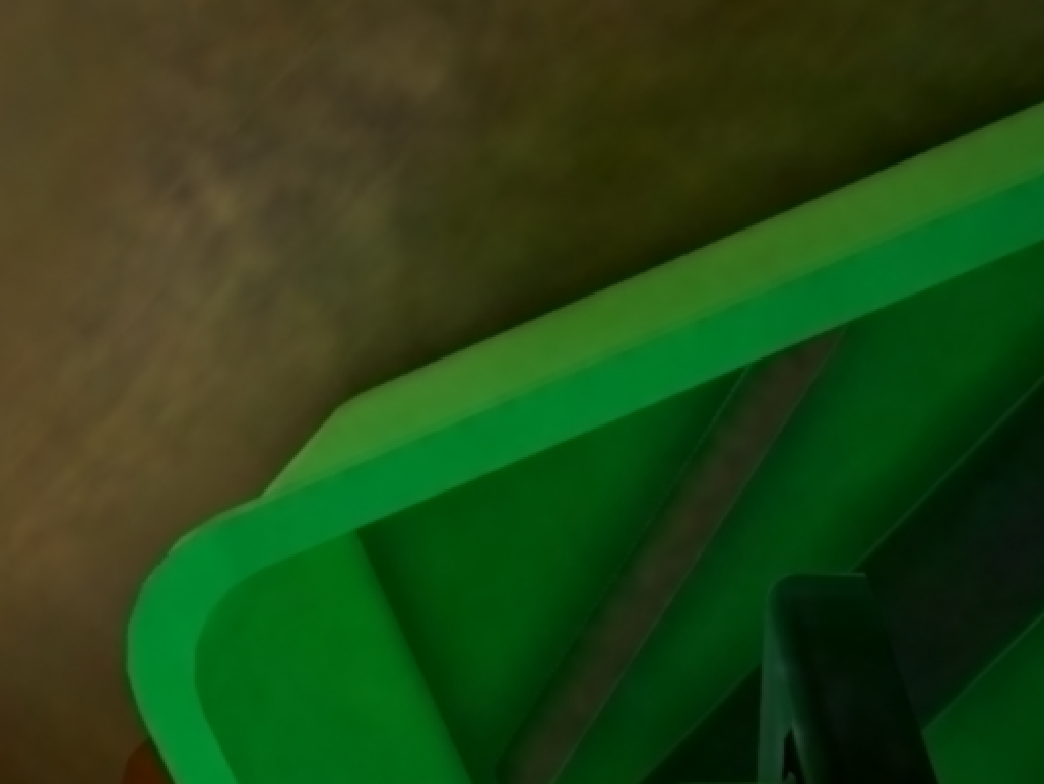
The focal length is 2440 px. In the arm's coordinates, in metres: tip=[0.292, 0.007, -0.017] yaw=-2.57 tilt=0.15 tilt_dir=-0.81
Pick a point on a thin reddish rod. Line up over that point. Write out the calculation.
Thin reddish rod: at (622, 612)
Where the gripper would land: (858, 487)
Gap right in the picture: about -0.022 m
Gap up in the picture: about -0.012 m
Picture right, in the arm's axes = (cos(yaw), sin(yaw)) = (cos(-2.57), sin(-2.57)) = (-0.841, -0.541)
Picture up, in the arm's axes = (-sin(yaw), cos(yaw)) = (0.541, -0.841)
Move = gap right * picture right + gap up * picture up = -0.022 * (-0.841, -0.541) + (-0.012) * (0.541, -0.841) = (0.012, 0.022) m
Target = tip + move = (0.292, 0.007) + (0.012, 0.022) = (0.304, 0.029) m
Distance to move = sqrt(0.012^2 + 0.022^2) = 0.025 m
Lined up before moving (within 0.02 m)? 0.025 >= 0.02, so no
